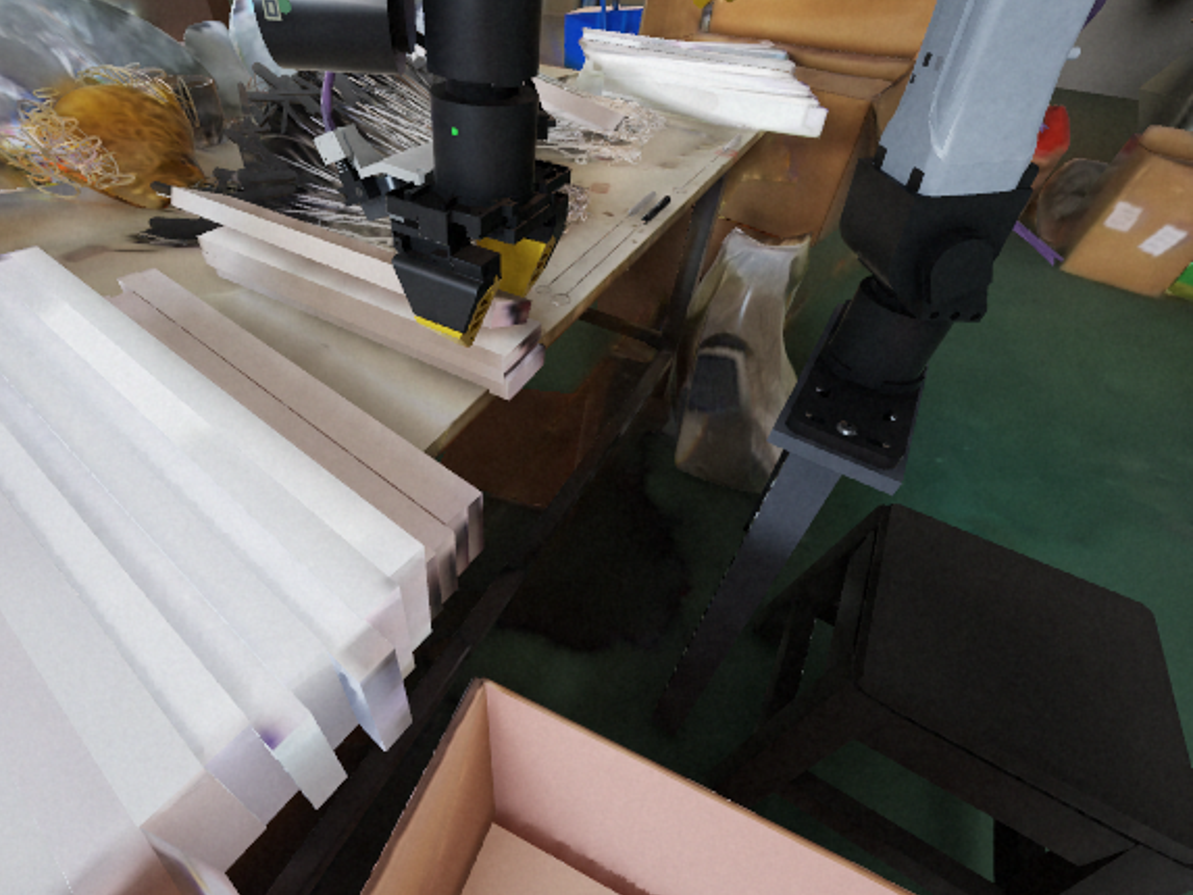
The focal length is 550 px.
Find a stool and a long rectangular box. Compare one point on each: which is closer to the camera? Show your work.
Stool: pixel (1006, 735), depth ~ 49.7 cm
Long rectangular box: pixel (327, 242), depth ~ 39.2 cm
Compare the depths: 39.2 < 49.7
Closer to the camera: long rectangular box
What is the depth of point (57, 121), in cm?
57.0
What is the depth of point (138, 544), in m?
0.175
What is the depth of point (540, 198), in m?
0.319
